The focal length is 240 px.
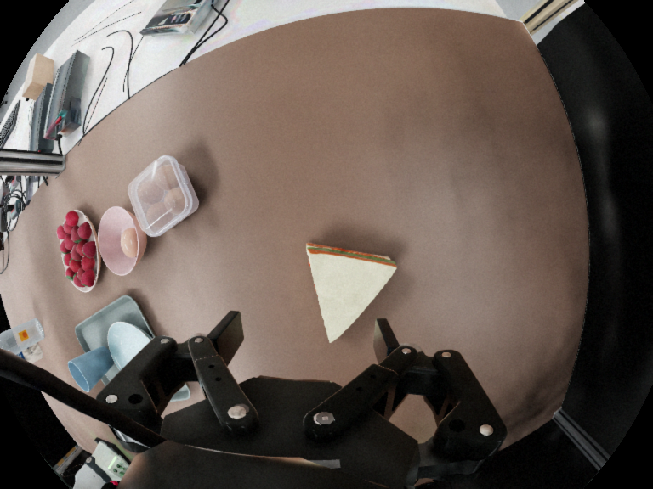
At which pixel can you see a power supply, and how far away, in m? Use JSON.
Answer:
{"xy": [78, 124], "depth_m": 0.316}

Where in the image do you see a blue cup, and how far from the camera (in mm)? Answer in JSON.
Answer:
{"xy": [99, 360], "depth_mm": 340}

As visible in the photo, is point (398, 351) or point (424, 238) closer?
point (398, 351)

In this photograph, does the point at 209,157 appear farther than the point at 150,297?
No

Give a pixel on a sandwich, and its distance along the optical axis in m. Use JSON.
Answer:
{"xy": [347, 278], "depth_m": 0.307}

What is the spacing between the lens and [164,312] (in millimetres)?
371

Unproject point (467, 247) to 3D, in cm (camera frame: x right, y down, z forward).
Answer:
(22.6, 0.5, 34.9)

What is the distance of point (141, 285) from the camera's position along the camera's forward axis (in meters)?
0.365

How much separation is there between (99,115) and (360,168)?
0.592m

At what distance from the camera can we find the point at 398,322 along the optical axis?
14.40 inches

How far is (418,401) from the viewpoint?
1.278 feet

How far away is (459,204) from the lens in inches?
13.38

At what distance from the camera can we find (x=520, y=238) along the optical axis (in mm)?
345

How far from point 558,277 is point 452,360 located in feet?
1.690

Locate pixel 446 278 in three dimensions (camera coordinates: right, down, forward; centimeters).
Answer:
(19.2, 5.5, 35.6)

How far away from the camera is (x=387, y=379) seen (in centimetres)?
7.8

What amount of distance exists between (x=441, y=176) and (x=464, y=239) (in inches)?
4.22

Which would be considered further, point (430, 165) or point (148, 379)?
point (430, 165)

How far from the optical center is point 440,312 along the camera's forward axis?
36.3 cm

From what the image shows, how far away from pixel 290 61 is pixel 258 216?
25.8cm

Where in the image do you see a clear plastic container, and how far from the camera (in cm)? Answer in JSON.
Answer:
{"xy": [153, 211], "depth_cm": 28.0}
